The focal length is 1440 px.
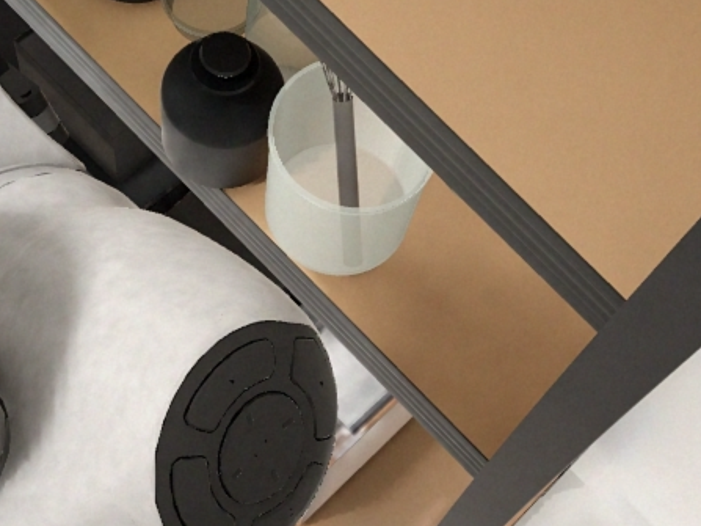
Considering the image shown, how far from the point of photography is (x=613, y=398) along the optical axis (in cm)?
74.0

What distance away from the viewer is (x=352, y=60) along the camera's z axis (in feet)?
2.361

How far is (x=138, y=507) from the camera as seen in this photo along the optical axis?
0.375 metres

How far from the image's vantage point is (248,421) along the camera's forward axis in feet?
1.270

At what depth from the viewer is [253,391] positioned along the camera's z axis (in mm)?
386

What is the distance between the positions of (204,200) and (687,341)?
512mm

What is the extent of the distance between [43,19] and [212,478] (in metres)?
0.762

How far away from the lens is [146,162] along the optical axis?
6.428ft

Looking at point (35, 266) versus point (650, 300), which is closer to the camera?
point (35, 266)

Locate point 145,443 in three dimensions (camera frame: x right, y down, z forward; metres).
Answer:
(-0.052, 0.046, 0.371)

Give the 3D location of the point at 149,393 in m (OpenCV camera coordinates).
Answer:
(-0.051, 0.033, 0.373)

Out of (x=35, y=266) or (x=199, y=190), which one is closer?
(x=35, y=266)

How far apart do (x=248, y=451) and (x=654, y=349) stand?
325mm

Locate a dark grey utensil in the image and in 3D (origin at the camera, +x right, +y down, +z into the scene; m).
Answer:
(347, 187), at (-0.002, -0.051, 0.967)

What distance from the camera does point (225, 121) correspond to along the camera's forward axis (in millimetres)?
956

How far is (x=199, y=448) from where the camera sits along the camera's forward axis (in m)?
0.376

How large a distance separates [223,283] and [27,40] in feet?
5.016

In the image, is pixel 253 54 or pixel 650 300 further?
pixel 253 54
